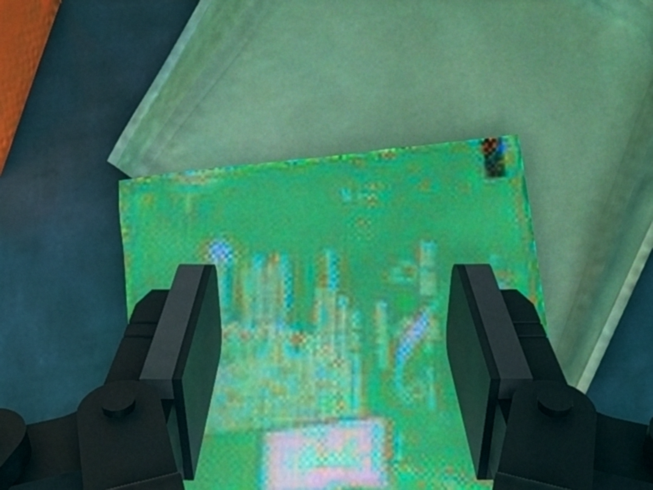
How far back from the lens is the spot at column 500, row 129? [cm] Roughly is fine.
20cm

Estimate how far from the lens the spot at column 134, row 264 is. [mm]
189mm

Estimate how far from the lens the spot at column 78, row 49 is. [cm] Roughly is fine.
20cm

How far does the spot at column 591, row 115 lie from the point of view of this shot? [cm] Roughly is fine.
20cm

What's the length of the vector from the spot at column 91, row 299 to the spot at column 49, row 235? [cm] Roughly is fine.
2cm

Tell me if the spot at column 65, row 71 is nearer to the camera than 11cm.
no

